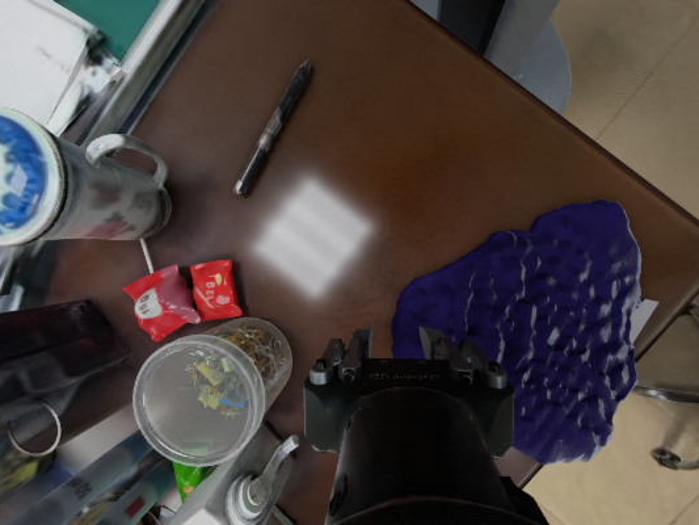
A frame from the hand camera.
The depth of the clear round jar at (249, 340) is 22.1 cm.
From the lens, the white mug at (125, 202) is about 22.5 cm away.
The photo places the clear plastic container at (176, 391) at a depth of 20.2 cm.
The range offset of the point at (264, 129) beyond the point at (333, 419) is 16.4 cm.
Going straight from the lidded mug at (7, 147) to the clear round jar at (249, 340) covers 18.8 cm.
